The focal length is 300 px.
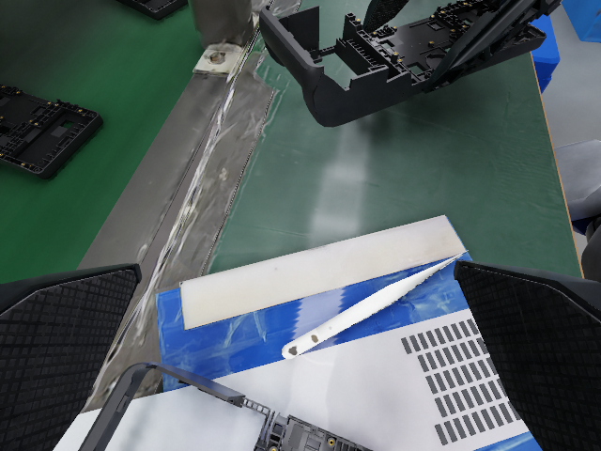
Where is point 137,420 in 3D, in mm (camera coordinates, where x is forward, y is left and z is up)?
(162, 87, -104)

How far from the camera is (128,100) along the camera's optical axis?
0.976ft

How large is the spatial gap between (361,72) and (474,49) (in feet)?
0.241

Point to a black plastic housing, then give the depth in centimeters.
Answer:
(298, 426), 15.4 centimeters

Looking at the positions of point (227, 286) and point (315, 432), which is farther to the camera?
point (227, 286)

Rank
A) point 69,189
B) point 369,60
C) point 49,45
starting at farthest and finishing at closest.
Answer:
point 49,45, point 69,189, point 369,60

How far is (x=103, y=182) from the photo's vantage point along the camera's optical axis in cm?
25.0

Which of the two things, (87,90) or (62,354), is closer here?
(62,354)

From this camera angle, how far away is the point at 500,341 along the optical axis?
0.062 m

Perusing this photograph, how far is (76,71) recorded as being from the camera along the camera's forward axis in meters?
0.318

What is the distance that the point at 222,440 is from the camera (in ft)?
0.520

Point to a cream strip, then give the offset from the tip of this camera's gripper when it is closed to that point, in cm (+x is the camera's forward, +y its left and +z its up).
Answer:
(363,256), offset (12.9, -4.3, -1.3)

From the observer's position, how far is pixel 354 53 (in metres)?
0.223

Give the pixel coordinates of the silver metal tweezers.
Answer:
(395,290)

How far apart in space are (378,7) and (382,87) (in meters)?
0.092

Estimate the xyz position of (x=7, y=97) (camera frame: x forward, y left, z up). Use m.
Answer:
(0.291, 0.282, 0.123)

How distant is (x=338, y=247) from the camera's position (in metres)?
0.211

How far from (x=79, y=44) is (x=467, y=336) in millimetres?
470

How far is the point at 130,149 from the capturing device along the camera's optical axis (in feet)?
0.875

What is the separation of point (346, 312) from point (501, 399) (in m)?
0.095
